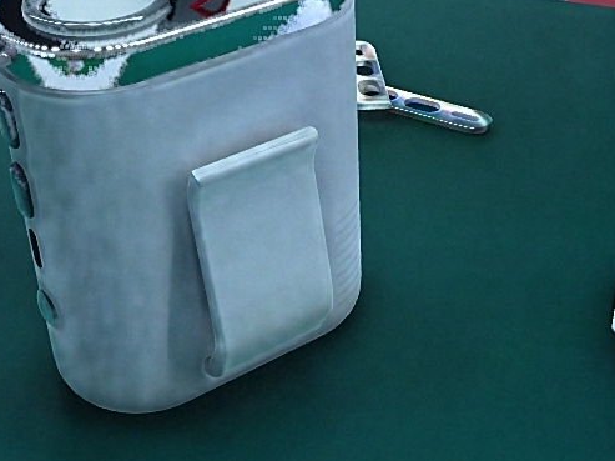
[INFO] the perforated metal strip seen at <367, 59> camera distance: 357 millimeters.
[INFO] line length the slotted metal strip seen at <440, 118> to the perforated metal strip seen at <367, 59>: 39 millimeters.
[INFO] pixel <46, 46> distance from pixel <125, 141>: 20 millimeters.
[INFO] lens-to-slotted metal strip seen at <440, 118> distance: 329 millimeters.
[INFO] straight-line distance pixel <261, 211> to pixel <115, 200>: 27 millimeters.
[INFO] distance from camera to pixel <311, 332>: 256 millimeters.
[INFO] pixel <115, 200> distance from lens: 213 millimeters.
